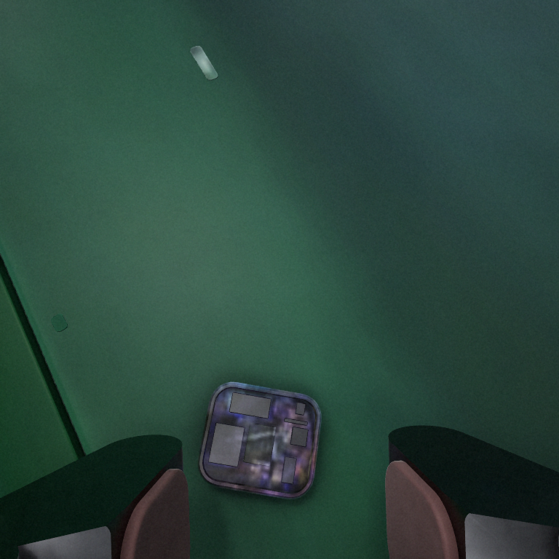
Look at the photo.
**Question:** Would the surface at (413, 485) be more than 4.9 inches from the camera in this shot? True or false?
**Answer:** False.

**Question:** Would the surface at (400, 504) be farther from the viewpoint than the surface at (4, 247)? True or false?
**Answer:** False.

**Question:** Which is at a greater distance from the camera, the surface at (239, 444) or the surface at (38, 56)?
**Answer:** The surface at (38, 56), it's more distant.

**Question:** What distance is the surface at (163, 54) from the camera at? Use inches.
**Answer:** The camera is 8.9 inches from the surface at (163, 54).

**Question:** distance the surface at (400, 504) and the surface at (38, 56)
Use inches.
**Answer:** Best guess: 9.7 inches.

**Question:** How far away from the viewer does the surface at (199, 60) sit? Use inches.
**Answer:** Estimated at 8.9 inches.

